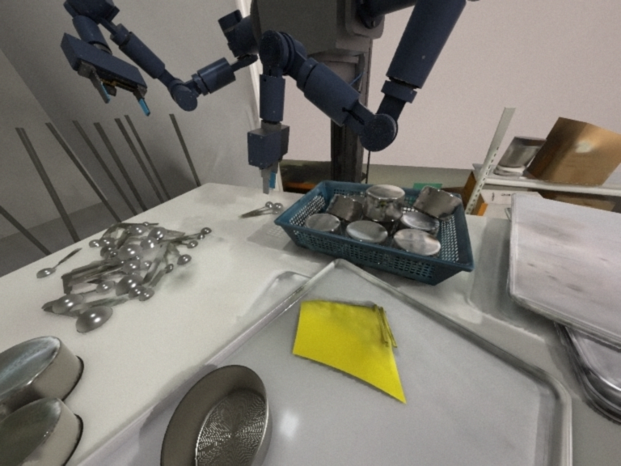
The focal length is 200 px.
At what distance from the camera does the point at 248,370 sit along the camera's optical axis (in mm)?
205

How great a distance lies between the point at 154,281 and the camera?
0.377 meters

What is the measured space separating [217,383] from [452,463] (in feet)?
0.778

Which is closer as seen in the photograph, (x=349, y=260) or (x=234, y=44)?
(x=349, y=260)

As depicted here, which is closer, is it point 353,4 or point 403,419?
point 403,419

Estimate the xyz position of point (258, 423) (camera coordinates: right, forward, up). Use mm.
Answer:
(-55, 208, -200)

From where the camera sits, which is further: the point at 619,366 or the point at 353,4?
the point at 353,4

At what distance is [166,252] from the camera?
0.460 metres

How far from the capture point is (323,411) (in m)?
0.215

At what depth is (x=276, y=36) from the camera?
0.388 metres

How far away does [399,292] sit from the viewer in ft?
1.046

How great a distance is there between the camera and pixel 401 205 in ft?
1.340

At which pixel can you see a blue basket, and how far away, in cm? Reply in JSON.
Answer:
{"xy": [461, 230], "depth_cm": 34.5}

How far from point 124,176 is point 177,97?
0.839m

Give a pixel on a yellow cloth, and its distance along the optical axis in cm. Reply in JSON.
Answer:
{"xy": [348, 345], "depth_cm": 26.0}

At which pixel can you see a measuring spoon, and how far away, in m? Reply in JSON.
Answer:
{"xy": [133, 294], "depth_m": 0.359}

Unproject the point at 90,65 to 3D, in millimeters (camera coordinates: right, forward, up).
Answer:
(-583, 526, 443)

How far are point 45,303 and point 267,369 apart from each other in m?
0.434

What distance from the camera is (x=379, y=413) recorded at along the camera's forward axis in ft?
0.691

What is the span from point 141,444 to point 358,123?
586mm
